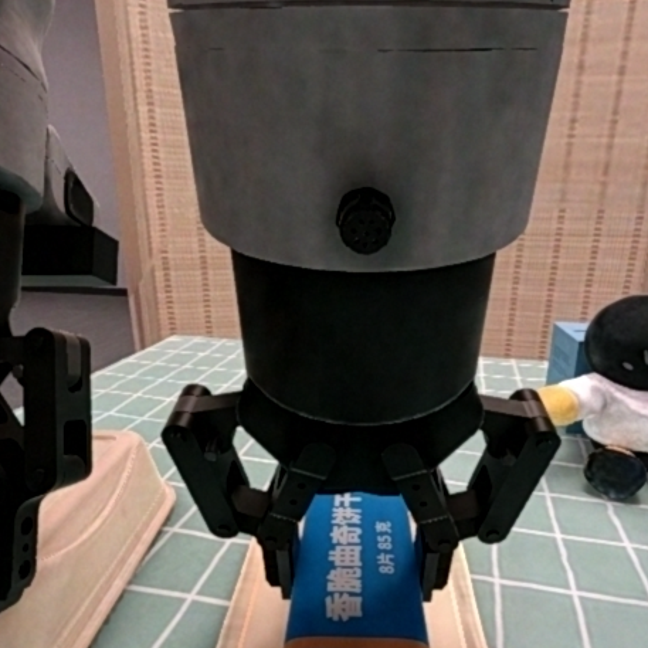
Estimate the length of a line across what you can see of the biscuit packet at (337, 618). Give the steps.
True span ~ 5.0 cm
Endpoints: (288, 618), (425, 618)
Span in pixels = 425 - 288 = 137 px
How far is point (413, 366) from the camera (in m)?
0.128
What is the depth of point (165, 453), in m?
0.413
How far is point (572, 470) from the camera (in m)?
0.391
